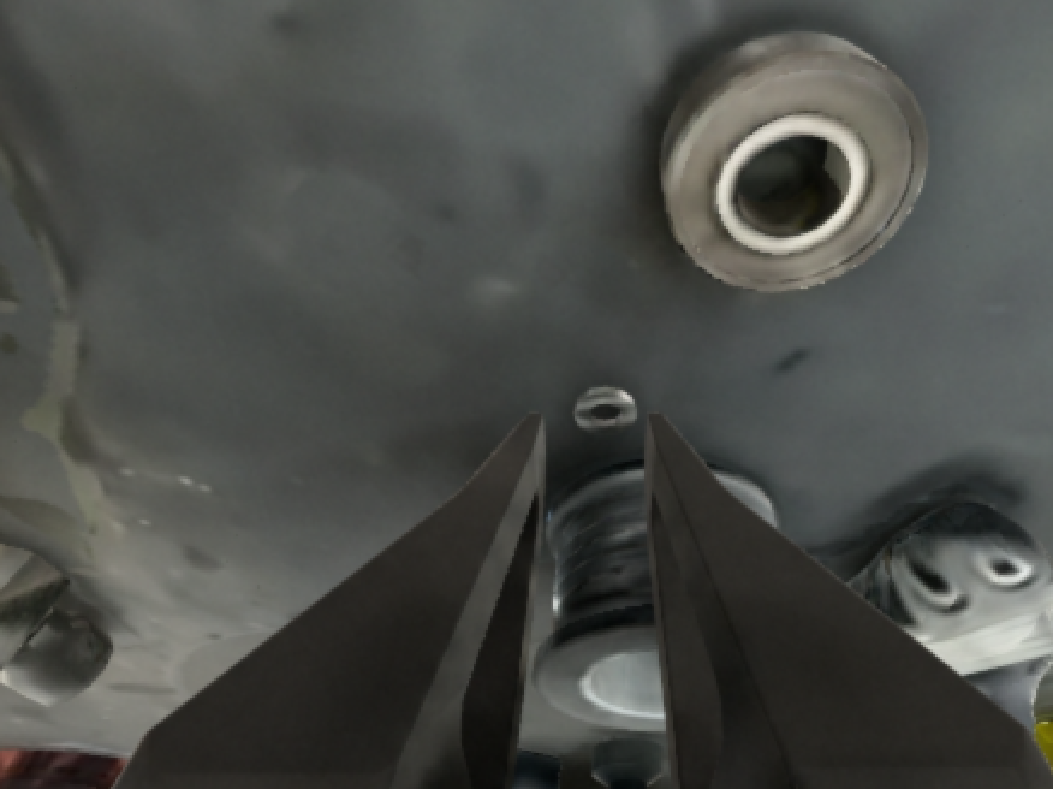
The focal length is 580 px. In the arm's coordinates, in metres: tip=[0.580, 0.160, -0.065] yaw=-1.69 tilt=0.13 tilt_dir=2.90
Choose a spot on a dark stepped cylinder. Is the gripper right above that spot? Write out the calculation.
Dark stepped cylinder: at (640, 761)
Spot straight below the gripper: (596, 407)
Error right in the image ≈ 0.020 m
Error up in the image ≈ -0.203 m
Image right, in the arm's axes = (cos(yaw), sin(yaw)) = (cos(-1.69), sin(-1.69)) = (-0.119, -0.993)
Image up, in the arm's axes = (-sin(yaw), cos(yaw)) = (0.993, -0.119)
Move = error right × image right + error up × image up = 0.020 × (-0.119, -0.993) + (-0.203) × (0.993, -0.119) = (-0.204, 0.004) m
Target = tip + move = (0.580, 0.160) + (-0.204, 0.004) = (0.376, 0.164) m
Distance to move = √((-0.204)² + 0.004²) = 0.204 m
Lined up (within 0.02 m)? 0.204 ≥ 0.02, so no
